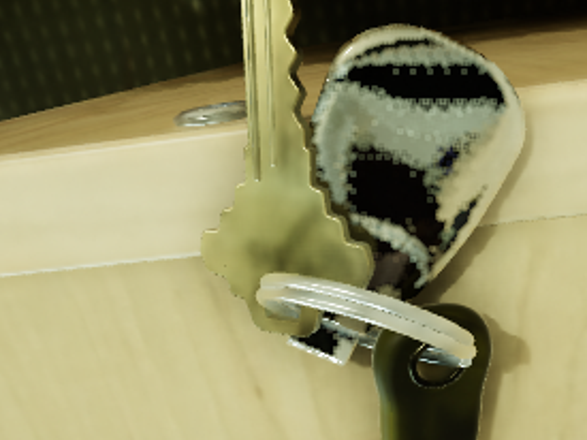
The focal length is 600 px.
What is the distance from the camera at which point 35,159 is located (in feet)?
0.309

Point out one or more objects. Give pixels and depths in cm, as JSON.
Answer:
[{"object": "keys", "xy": [436, 169], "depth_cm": 7.9}]

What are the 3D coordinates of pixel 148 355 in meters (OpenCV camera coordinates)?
(-0.024, 0.024, 0.104)

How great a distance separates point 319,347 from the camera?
0.089 m

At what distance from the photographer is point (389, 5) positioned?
765 mm

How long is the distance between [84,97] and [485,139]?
0.859 metres

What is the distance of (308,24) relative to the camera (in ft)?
2.592

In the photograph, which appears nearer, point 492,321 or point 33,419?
point 492,321

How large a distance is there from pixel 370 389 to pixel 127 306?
43mm

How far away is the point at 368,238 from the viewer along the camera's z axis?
0.083 metres

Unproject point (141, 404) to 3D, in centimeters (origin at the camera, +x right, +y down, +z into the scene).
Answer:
(-2.6, 3.3, 10.7)

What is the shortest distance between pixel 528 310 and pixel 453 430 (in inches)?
0.88

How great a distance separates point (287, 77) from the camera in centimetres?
7.9

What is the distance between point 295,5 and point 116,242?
0.143ft

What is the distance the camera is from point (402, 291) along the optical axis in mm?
85

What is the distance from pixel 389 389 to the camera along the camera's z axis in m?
0.085
